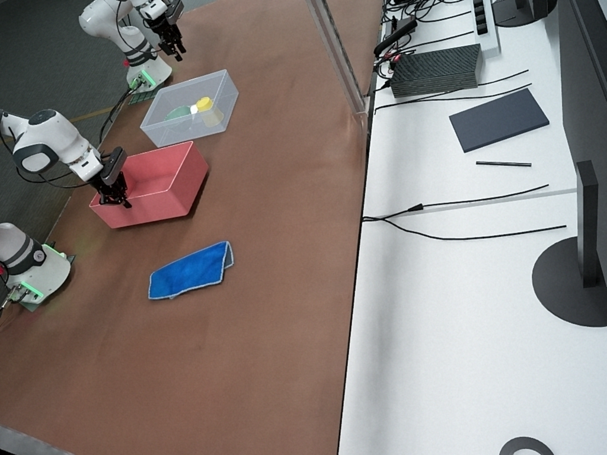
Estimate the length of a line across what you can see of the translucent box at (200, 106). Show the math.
True size ≈ 37.6 cm
Opposite edges: (140, 125), (237, 96)
Size in pixels = √((237 - 140)² + (125 - 96)²) = 101 px
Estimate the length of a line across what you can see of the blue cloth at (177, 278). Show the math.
True size ≈ 26.2 cm
Opposite edges: (148, 290), (233, 256)
Size in pixels = √((233 - 148)² + (290 - 256)²) = 92 px
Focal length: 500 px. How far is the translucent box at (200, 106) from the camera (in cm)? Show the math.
Depth = focal length × true size / size in pixels = 500 × 37.6 / 101 = 186.1 cm
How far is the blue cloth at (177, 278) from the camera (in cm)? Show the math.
Depth = focal length × true size / size in pixels = 500 × 26.2 / 92 = 142.4 cm
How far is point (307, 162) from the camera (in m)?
1.50
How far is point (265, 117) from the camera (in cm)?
174.5
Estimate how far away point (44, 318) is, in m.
1.54
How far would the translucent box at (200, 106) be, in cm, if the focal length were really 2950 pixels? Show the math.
Depth = focal length × true size / size in pixels = 2950 × 37.6 / 101 = 1098.2 cm
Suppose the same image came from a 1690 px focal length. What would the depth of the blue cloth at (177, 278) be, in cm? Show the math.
Depth = focal length × true size / size in pixels = 1690 × 26.2 / 92 = 481.3 cm
